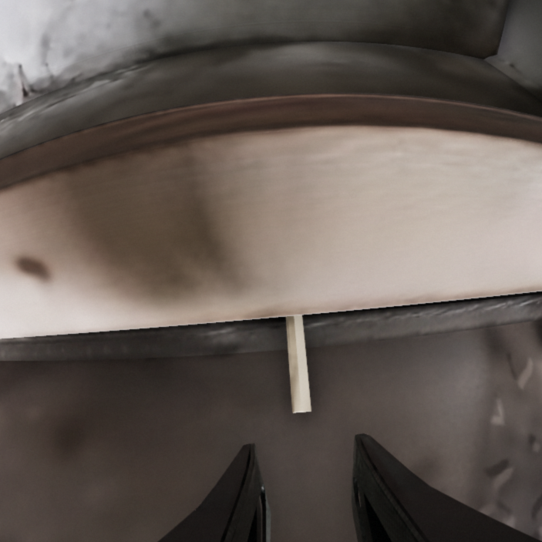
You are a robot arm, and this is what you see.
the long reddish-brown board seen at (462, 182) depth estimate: 97 mm
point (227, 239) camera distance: 113 mm
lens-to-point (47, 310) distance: 133 mm
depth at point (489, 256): 123 mm
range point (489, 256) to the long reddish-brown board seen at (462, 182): 45 mm
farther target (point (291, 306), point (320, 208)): point (291, 306)
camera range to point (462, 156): 90 mm
